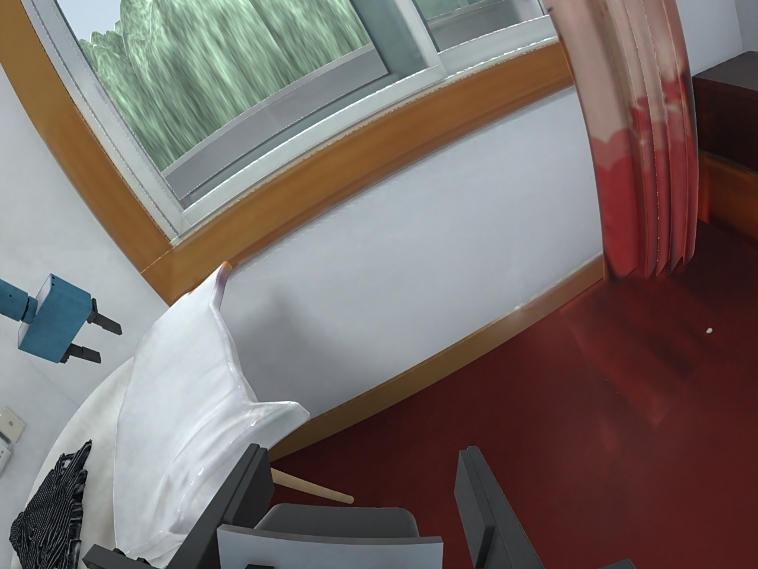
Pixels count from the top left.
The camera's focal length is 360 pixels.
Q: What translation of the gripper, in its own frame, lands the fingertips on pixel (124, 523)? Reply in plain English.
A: 26.8 cm to the left, 20.4 cm down and 10.4 cm forward in the gripper frame.
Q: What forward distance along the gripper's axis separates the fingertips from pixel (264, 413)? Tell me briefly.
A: 13.1 cm in the pointing direction.
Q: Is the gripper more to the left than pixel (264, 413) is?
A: no
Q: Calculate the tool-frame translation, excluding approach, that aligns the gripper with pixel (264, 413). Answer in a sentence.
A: Aligning the claw with pixel (264, 413) in the gripper frame takes 8.4 cm to the left and 5.0 cm down.
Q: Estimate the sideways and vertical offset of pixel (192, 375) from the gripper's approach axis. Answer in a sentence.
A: The in-plane displacement from the gripper axis to pixel (192, 375) amounts to 23.3 cm to the left and 8.9 cm down.
